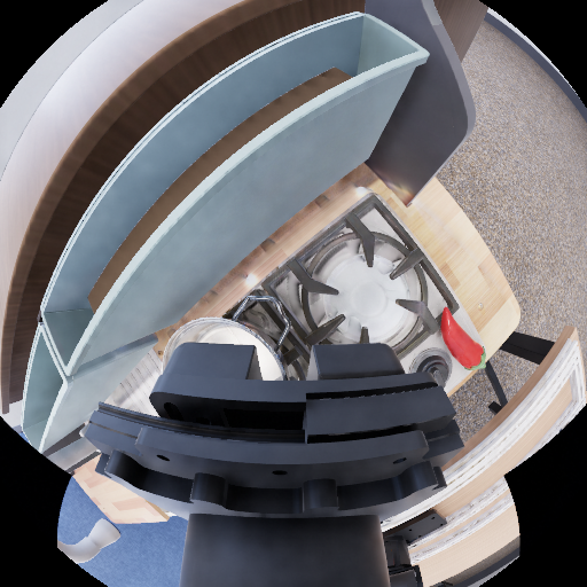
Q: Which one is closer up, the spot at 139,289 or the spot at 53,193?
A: spot at 139,289
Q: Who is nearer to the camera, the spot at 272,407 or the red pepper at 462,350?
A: spot at 272,407
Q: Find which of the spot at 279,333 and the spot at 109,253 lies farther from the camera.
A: spot at 279,333
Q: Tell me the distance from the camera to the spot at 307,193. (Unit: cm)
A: 15.6
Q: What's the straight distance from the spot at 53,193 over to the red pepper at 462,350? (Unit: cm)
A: 40.8
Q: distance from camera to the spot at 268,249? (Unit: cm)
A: 23.6
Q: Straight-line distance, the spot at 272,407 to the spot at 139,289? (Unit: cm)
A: 9.1
